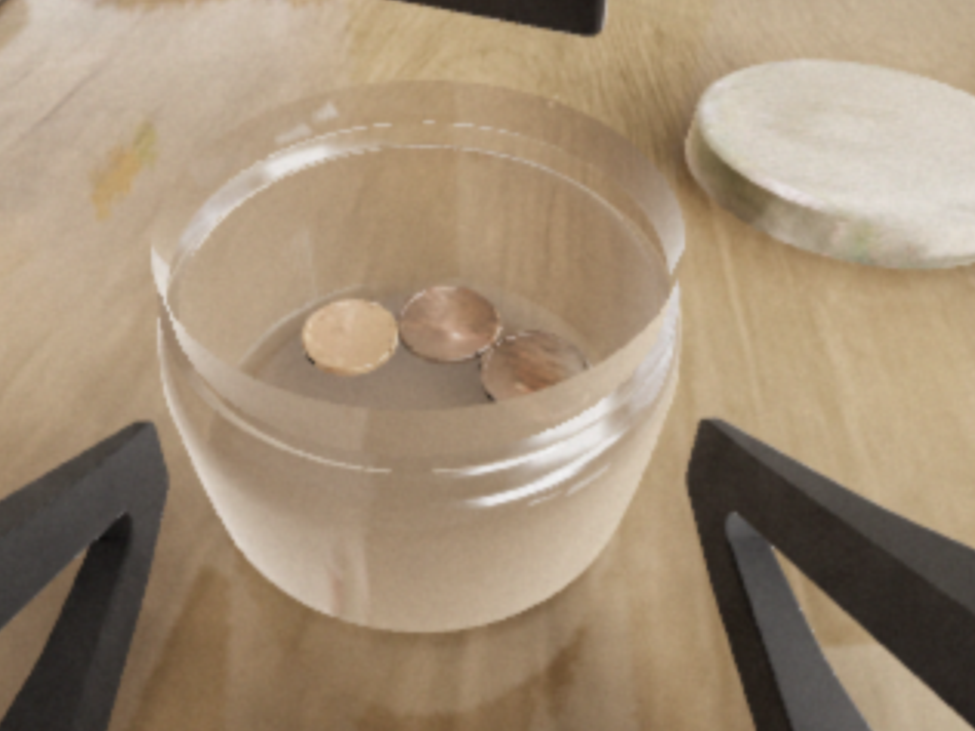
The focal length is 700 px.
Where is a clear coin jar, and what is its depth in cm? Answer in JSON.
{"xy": [322, 186], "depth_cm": 15.0}
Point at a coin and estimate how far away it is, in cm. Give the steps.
Location: (467, 322)
Endpoints: (394, 323), (499, 323)
Span in pixels = 499 - 394 = 105 px
Physical span ~ 2.4 cm
Depth = focal length * physical span / span in pixels = 700 * 2.4 / 105 = 16.0 cm
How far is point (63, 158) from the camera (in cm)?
22.4
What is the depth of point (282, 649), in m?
0.12
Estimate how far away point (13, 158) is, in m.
0.23
